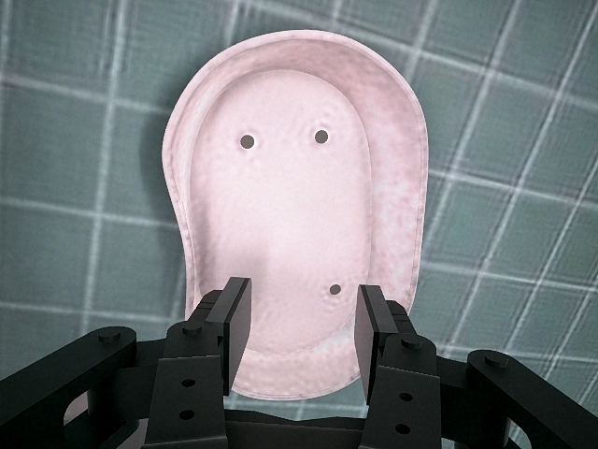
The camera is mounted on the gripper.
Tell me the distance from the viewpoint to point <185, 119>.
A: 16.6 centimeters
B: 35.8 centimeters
A
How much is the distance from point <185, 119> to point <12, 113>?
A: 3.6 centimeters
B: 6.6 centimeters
B
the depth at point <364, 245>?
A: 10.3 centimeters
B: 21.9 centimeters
B
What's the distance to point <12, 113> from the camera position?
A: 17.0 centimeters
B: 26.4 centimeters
A
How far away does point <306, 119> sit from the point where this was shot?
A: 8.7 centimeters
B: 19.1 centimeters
B
